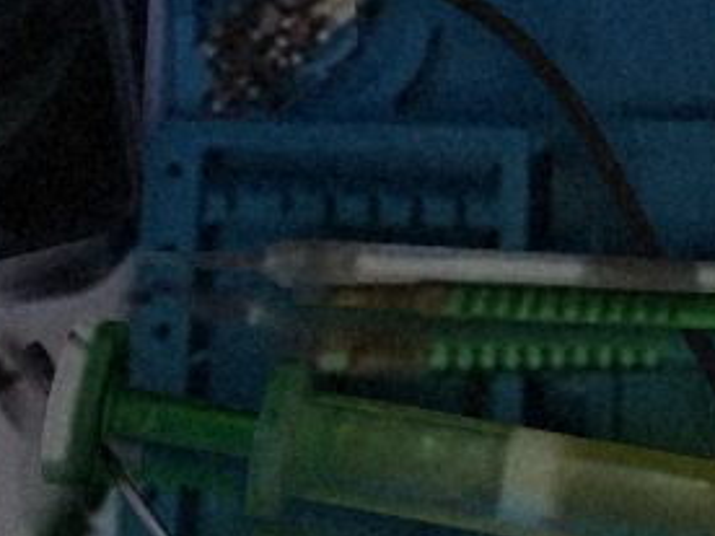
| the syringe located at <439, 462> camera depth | 632 mm |
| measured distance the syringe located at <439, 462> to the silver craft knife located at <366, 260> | 40 mm |
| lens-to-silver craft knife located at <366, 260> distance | 646 mm |
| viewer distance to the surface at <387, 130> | 669 mm |
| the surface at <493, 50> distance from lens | 673 mm |
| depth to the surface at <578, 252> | 660 mm |
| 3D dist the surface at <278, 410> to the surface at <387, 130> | 66 mm |
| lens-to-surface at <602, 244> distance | 660 mm |
